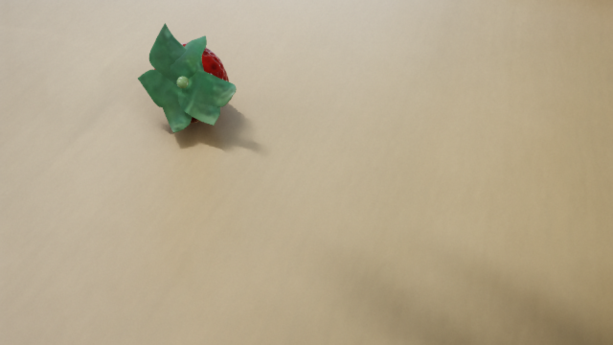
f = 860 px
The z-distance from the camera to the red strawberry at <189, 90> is 0.357 m.
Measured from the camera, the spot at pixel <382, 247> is 0.300 m away.
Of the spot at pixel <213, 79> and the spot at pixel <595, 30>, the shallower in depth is the spot at pixel <213, 79>.
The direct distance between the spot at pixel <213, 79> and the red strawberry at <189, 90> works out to 0.011 m.
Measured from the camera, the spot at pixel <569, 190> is 0.336 m away.
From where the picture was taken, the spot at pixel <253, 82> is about 0.409 m away.
